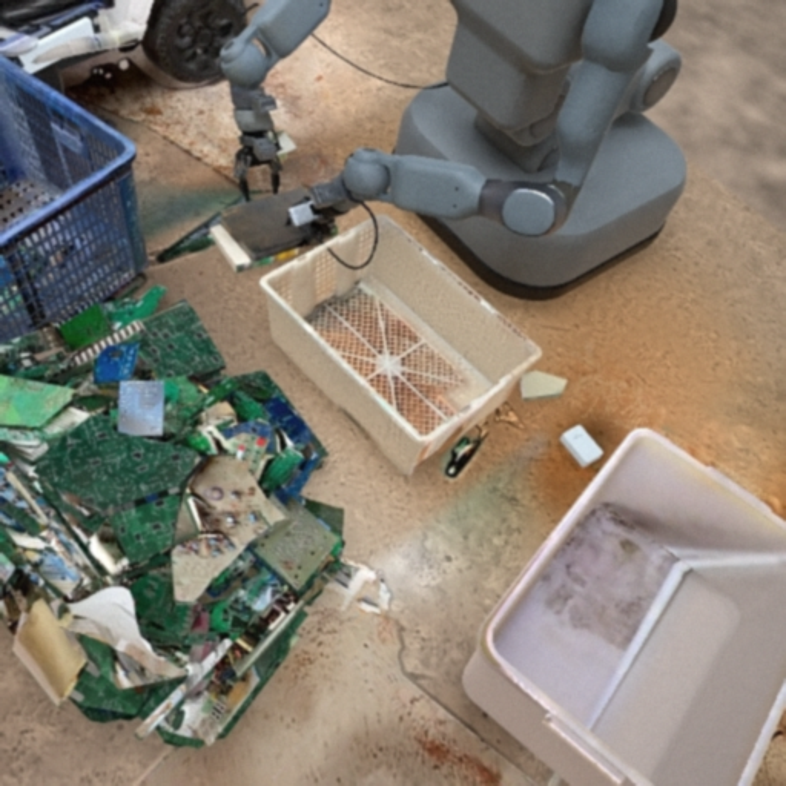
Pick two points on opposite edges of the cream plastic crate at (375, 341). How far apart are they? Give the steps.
Real size ≈ 48.9 cm
Opposite edges: (311, 250), (481, 420)
Size in pixels = √((481 − 311)² + (420 − 250)²) = 240 px
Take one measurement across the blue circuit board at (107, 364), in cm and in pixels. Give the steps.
Real size ≈ 7.7 cm
Opposite edges: (92, 366), (136, 362)
Size in pixels = √((136 − 92)² + (366 − 362)²) = 44 px
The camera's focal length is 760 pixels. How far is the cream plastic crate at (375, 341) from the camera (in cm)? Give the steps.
Distance from the camera = focal length × real size / size in pixels = 760 × 48.9 / 240 = 154.8 cm
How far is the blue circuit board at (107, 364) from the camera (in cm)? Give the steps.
Distance from the camera = focal length × real size / size in pixels = 760 × 7.7 / 44 = 133.0 cm
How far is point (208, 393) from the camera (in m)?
1.355
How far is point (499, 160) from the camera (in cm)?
166.8
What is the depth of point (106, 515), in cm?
114.3
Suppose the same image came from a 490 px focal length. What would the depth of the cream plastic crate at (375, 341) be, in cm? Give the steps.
Distance from the camera = focal length × real size / size in pixels = 490 × 48.9 / 240 = 99.8 cm
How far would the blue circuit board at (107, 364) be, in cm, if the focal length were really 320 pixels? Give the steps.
Distance from the camera = focal length × real size / size in pixels = 320 × 7.7 / 44 = 56.0 cm
